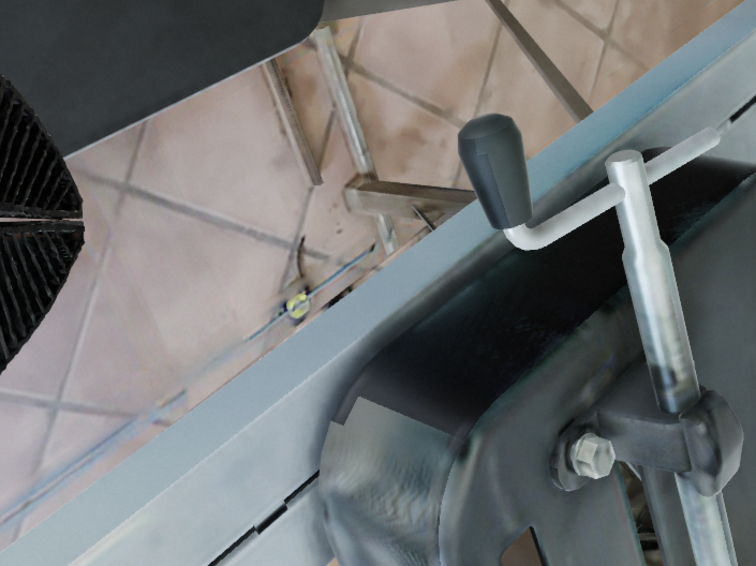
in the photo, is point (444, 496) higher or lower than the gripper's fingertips lower
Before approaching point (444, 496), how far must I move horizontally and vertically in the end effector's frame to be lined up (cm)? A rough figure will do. right 9 cm, down 8 cm
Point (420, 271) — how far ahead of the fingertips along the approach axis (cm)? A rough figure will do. 16 cm
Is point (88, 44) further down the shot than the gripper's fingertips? no
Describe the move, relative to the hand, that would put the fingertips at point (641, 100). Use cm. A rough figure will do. right 17 cm, up 6 cm, forward 25 cm
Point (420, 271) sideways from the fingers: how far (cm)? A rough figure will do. right 8 cm
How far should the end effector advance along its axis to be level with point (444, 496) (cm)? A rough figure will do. 8 cm
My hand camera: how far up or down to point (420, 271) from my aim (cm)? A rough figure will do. down 2 cm
